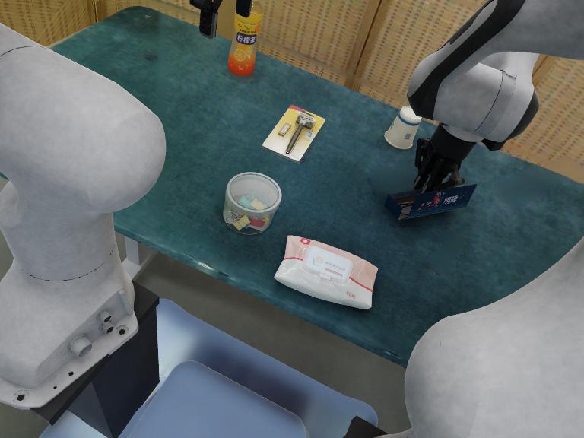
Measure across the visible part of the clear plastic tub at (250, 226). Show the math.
Actual size ~ 8.7 cm
Edges: (222, 212), (269, 226)
Size in the image = sqrt((269 - 222)**2 + (226 - 212)**2) = 49 px
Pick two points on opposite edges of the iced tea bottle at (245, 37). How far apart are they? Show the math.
Actual size ~ 5.7 cm
Edges: (233, 36), (256, 39)
Size in the image = sqrt((256 - 233)**2 + (39 - 36)**2) = 23 px
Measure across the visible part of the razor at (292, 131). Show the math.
Actual size ~ 10.2 cm
Edges: (276, 122), (312, 144)
Size in the image = sqrt((312 - 276)**2 + (144 - 122)**2) = 42 px
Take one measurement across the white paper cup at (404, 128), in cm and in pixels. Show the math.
Actual size ~ 6.2 cm
Edges: (393, 120), (415, 135)
Size in the image = sqrt((415 - 393)**2 + (135 - 120)**2) = 27 px
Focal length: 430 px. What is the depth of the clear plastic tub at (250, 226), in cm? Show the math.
Depth = focal length * actual size / size in the image = 430 * 8.7 / 49 = 76.3 cm
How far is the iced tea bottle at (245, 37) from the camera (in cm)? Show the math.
Depth = focal length * actual size / size in the image = 430 * 5.7 / 23 = 106.6 cm
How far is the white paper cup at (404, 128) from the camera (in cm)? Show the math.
Depth = focal length * actual size / size in the image = 430 * 6.2 / 27 = 98.7 cm
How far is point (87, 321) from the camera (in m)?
0.531
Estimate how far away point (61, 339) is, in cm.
51.0
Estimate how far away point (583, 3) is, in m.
0.392
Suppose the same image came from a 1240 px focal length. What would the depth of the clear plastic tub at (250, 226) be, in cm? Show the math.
Depth = focal length * actual size / size in the image = 1240 * 8.7 / 49 = 220.2 cm
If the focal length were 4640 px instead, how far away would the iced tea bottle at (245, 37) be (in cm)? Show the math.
Depth = focal length * actual size / size in the image = 4640 * 5.7 / 23 = 1149.9 cm
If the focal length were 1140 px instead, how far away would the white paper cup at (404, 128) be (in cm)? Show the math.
Depth = focal length * actual size / size in the image = 1140 * 6.2 / 27 = 261.8 cm
